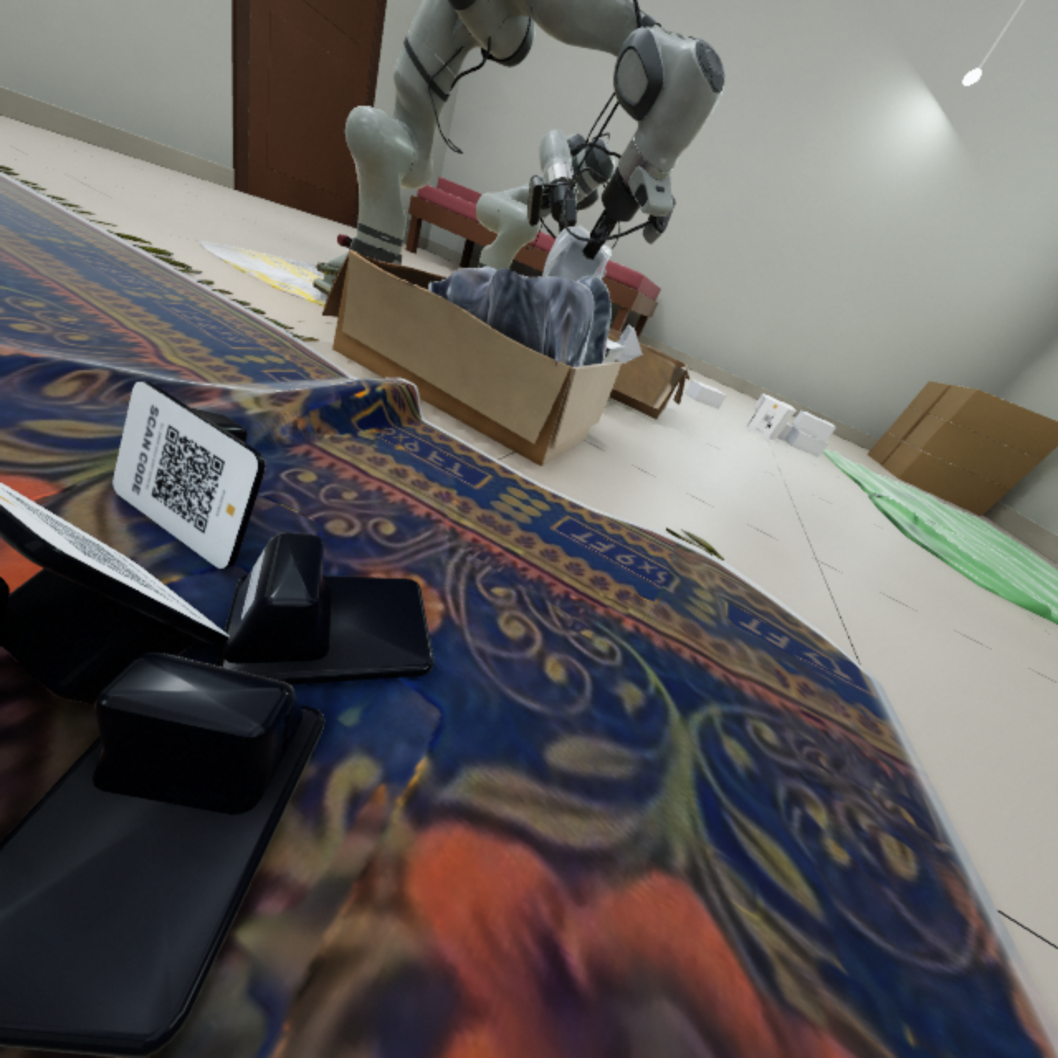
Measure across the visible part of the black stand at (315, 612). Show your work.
Real size ≈ 14.2 cm
Edge pixels: (235, 592), (431, 641)
Size in the image = √((431 − 235)² + (641 − 592)²) = 202 px
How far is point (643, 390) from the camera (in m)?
1.335
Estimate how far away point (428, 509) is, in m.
0.498
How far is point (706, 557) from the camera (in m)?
0.661
